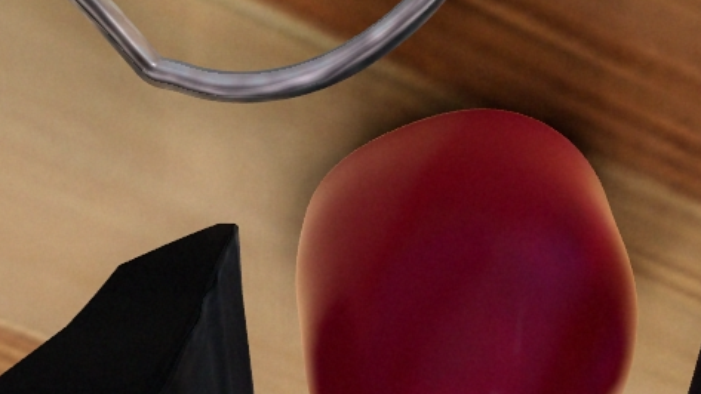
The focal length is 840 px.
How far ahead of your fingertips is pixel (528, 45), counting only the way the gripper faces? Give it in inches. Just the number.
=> 0.9
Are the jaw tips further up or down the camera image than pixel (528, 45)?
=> down
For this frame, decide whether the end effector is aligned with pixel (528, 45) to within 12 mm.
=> no
